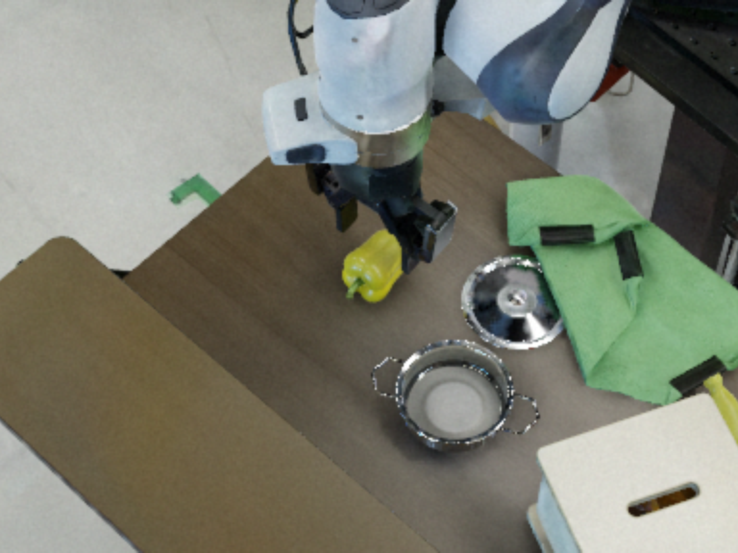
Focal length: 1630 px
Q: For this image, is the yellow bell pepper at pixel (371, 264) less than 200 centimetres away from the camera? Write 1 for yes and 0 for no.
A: 1
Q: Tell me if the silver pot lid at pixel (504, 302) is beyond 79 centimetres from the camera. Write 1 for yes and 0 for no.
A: 1
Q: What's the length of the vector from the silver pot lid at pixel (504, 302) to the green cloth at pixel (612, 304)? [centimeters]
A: It's about 10 centimetres.
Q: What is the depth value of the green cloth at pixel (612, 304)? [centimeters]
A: About 144 centimetres from the camera.
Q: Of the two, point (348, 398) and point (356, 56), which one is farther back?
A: Point (348, 398), by depth.
